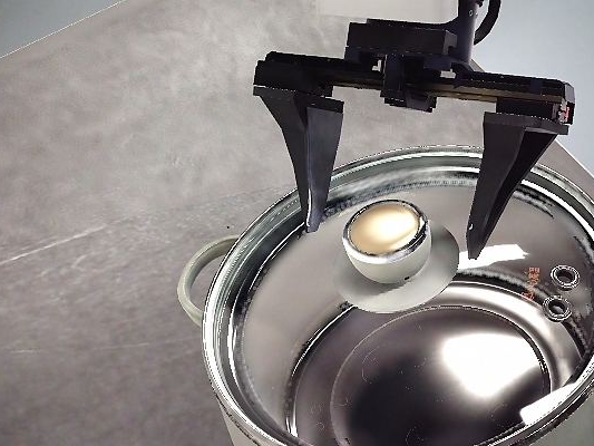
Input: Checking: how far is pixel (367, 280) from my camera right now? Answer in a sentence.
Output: Along the camera's viewing axis, pixel (367, 280) is 67.3cm out.
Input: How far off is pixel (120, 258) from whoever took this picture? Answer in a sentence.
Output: In camera coordinates, pixel (120, 258) has a depth of 98.5cm.
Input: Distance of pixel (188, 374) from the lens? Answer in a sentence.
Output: The picture puts pixel (188, 374) at a depth of 88.3cm.
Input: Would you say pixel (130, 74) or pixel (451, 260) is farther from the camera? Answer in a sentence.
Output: From the camera's viewpoint, the farther of pixel (130, 74) and pixel (451, 260) is pixel (130, 74).
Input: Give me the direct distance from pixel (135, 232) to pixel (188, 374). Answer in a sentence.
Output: Pixel (135, 232) and pixel (188, 374) sit about 16.3cm from each other.
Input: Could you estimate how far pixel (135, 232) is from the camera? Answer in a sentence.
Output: From where the picture was taken, pixel (135, 232) is about 100.2cm away.
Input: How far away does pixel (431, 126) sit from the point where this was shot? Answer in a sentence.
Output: The distance from the camera to pixel (431, 126) is 100.2cm.
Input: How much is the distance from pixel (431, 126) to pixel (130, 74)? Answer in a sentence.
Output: Pixel (130, 74) lies at a distance from pixel (431, 126) of about 30.7cm.
